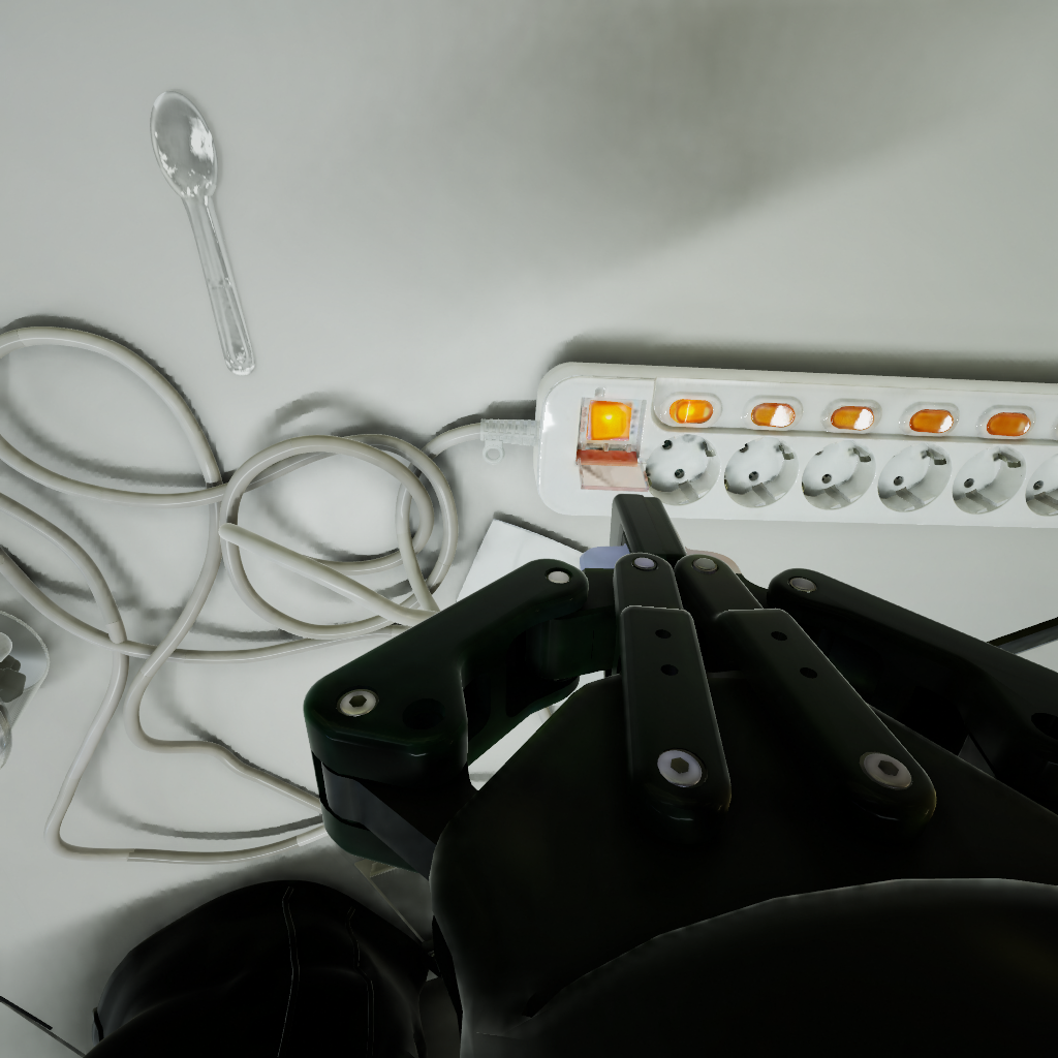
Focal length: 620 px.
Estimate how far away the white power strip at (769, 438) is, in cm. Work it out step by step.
True span ≈ 7.8 cm
Endpoints: (767, 520), (772, 371)
Span in pixels = √((772 - 767)² + (520 - 371)²) = 149 px
Depth = focal length · true span / span in pixels = 620 · 7.8 / 149 = 32.5 cm
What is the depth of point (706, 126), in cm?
28.5
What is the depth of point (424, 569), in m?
0.38
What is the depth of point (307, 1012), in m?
0.39
